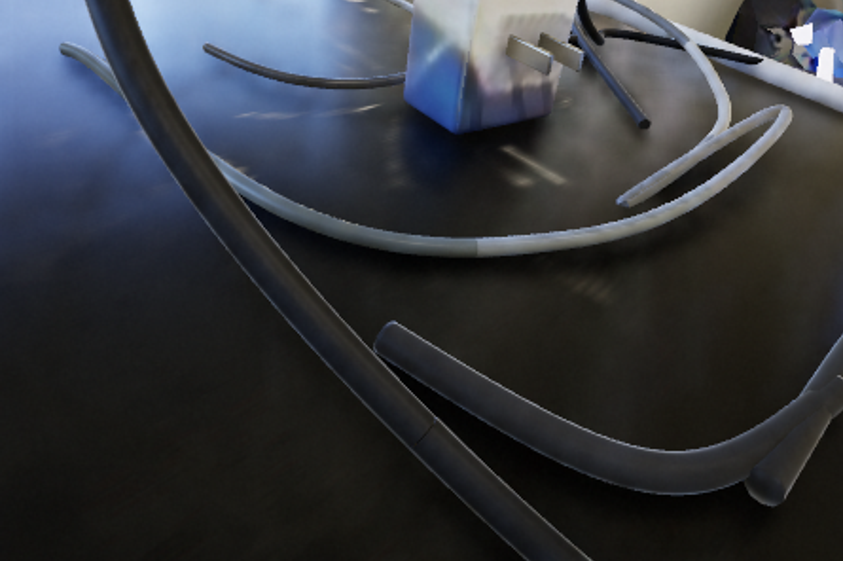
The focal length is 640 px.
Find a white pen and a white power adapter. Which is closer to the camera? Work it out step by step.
White pen: pixel (790, 78), depth ≈ 28.5 cm
White power adapter: pixel (484, 33), depth ≈ 17.1 cm
Compare the depths: 17.1 < 28.5
Closer to the camera: white power adapter
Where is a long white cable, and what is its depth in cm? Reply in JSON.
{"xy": [281, 203], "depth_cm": 13.4}
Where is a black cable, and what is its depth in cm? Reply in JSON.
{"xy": [290, 285], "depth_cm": 7.1}
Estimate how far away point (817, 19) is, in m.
1.407
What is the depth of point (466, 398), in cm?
9.8
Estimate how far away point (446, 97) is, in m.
0.182
